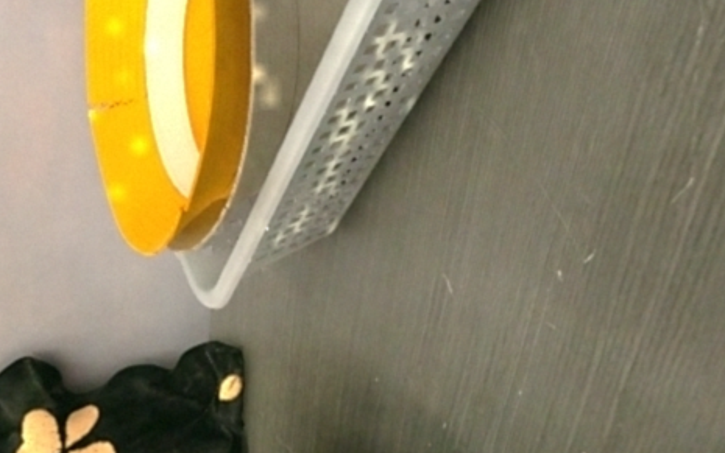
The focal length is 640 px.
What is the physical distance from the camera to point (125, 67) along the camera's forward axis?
0.459 m

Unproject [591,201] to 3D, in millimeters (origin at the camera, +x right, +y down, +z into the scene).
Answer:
(95, -9, 318)

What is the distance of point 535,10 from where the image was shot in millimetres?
332

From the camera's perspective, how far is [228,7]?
28.0 centimetres

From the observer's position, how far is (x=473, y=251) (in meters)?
0.373

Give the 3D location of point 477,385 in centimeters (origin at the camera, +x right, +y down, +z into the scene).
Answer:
(5.9, 9.1, 37.9)

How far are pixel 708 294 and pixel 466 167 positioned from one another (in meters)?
0.130

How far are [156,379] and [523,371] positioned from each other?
1.402ft

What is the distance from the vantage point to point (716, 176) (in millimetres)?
279

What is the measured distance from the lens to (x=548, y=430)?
34.5 centimetres

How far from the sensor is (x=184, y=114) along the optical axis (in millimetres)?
466

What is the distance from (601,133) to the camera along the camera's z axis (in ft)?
1.025

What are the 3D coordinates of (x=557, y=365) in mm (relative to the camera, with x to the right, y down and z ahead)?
(88, 69, 338)

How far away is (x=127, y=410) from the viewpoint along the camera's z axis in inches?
23.63
